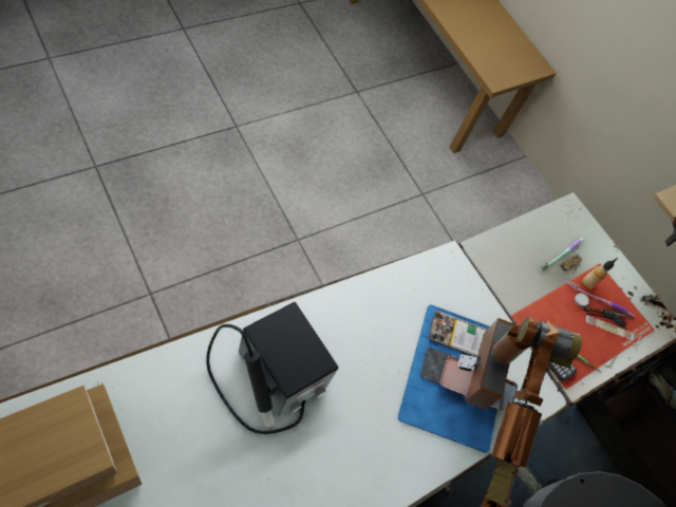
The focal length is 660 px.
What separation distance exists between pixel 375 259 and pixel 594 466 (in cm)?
110.3

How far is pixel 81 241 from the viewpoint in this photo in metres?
2.434

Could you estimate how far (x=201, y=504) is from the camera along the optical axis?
1.209 metres

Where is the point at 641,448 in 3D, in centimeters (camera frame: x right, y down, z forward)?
(95.9, 61.6, 208.3)

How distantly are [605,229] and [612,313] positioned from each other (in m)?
1.309

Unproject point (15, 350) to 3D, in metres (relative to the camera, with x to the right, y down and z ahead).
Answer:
(-1.079, 0.323, 2.205)

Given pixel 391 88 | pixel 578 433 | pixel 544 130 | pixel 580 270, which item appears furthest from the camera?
pixel 391 88

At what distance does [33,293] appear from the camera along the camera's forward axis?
7.572 feet

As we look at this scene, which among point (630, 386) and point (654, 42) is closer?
point (630, 386)

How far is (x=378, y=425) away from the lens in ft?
4.396

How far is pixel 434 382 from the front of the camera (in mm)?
1402

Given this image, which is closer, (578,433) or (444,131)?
(578,433)

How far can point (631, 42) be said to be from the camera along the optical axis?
2.341m

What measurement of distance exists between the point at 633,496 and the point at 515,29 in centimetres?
184.4

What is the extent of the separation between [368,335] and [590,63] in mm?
1686

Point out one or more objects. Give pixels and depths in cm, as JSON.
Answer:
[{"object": "blue work mat", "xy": [467, 423], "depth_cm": 137.2}, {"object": "orange bottle", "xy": [586, 282], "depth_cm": 157.4}, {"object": "hot air station", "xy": [307, 370], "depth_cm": 123.5}, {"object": "red anti-slip mat", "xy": [598, 348], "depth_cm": 151.7}]

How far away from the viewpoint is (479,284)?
154.3cm

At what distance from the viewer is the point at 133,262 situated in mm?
2431
